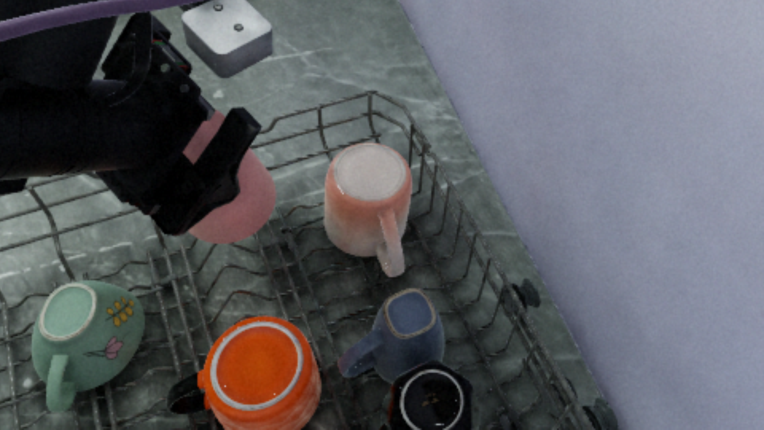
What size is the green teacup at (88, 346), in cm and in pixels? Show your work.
True span ≈ 9.0 cm
Endpoints: (51, 293), (110, 378)
Span in the image = √((110 - 51)² + (378 - 293)²) = 103 px
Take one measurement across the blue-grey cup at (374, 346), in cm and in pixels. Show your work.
True span ≈ 9.9 cm
Endpoints: (337, 363), (438, 318)
Span in the image = √((438 - 337)² + (363 - 318)²) = 111 px
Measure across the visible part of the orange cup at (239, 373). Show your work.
True span ≈ 9.8 cm
Endpoints: (194, 373), (319, 373)
Span in the image = 319 - 194 = 125 px
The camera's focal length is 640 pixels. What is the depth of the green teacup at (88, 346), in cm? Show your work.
Distance = focal length × true span / span in the image = 640 × 9.0 / 103 = 55.9 cm
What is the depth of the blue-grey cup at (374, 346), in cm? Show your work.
Distance = focal length × true span / span in the image = 640 × 9.9 / 111 = 57.1 cm
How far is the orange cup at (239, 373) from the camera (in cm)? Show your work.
Distance = focal length × true span / span in the image = 640 × 9.8 / 125 = 50.2 cm
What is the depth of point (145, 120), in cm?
40.0
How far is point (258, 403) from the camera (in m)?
0.49
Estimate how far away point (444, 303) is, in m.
0.66
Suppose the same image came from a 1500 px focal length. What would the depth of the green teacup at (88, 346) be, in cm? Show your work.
Distance = focal length × true span / span in the image = 1500 × 9.0 / 103 = 131.1 cm
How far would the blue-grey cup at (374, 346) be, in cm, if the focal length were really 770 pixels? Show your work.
Distance = focal length × true span / span in the image = 770 × 9.9 / 111 = 68.7 cm
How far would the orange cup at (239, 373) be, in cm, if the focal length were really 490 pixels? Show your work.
Distance = focal length × true span / span in the image = 490 × 9.8 / 125 = 38.4 cm
